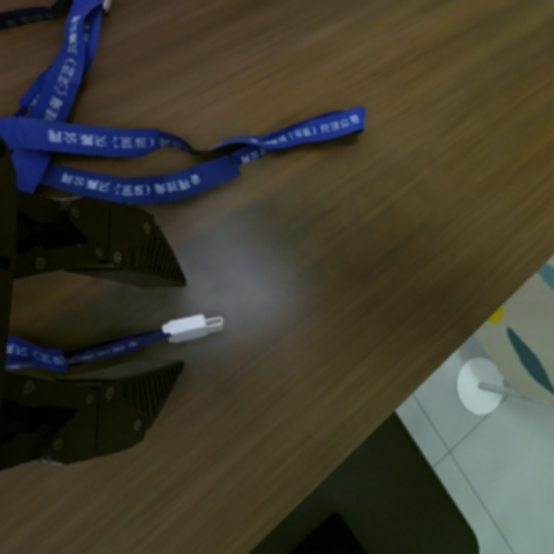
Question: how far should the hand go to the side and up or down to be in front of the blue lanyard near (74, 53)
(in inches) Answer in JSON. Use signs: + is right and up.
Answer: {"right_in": -3, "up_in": 8}

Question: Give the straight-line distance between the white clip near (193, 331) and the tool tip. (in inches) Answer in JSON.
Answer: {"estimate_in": 2}

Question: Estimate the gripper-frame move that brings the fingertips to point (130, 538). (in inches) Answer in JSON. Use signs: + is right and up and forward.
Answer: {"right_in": -2, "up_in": -6, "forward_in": 2}

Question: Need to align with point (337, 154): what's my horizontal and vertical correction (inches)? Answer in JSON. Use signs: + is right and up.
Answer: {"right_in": 4, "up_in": 6}

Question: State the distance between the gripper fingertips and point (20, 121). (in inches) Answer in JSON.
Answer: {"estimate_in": 7}

